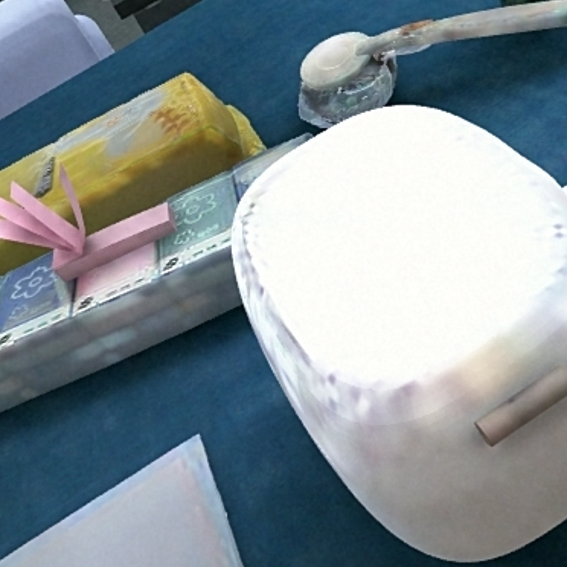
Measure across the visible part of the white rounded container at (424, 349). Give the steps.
Physical size: about 16.5 cm
Edges: (327, 129), (566, 518)
Apparent size = sqrt((566 - 327)^2 + (518 - 129)^2) = 457 px
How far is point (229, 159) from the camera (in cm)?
49.4
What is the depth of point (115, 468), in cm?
36.1
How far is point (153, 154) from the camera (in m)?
0.478
